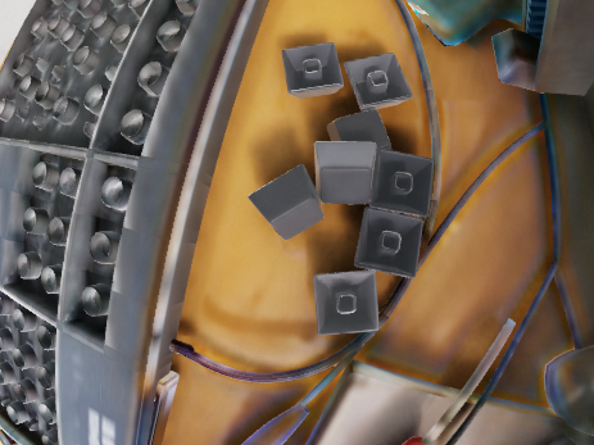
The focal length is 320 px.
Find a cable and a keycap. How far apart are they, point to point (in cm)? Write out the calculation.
Cable: at (418, 55), depth ≈ 9.8 cm
Keycap: at (334, 313), depth ≈ 9.9 cm
Gap in the image plane ≈ 9.5 cm
Depth gap = 9.9 − 9.8 = 0.1 cm
Total distance = √(gap in the image plane² + depth gap²) = √(9.5² + 0.1²) = 9.5 cm
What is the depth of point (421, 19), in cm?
10.0
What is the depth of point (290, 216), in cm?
8.8
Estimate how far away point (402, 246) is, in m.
0.10
